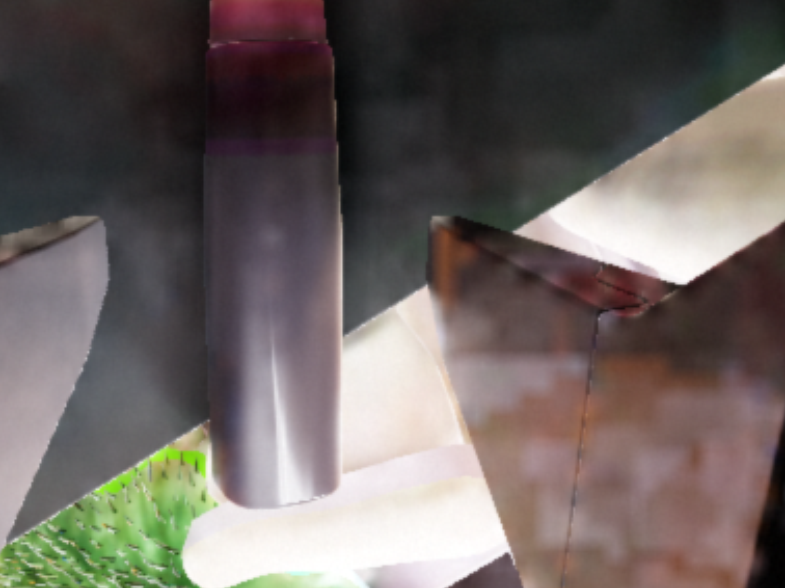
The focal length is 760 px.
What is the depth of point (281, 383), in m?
0.117
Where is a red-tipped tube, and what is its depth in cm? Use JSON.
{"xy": [283, 343], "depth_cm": 11.7}
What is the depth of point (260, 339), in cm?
11.6
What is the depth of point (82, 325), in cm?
10.0
